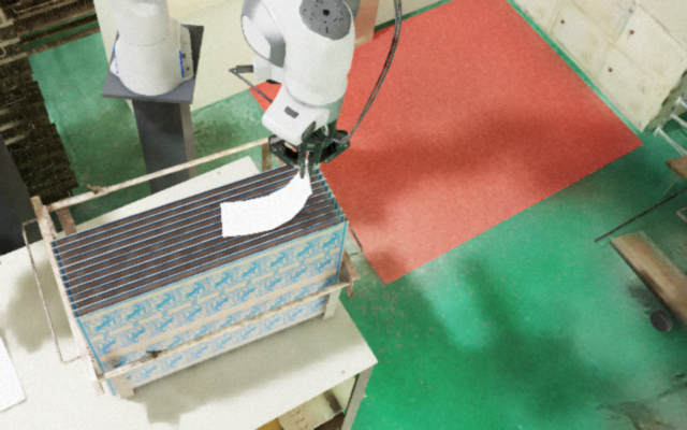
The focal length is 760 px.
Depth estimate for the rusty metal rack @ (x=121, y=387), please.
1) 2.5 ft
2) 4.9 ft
2) 4.9 ft

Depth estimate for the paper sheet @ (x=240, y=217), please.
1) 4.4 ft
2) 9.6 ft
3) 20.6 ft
1) 4.4 ft

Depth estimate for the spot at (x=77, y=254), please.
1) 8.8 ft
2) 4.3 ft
2) 4.3 ft

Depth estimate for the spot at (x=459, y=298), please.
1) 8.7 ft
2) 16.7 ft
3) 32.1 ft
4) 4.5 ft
1) 8.7 ft

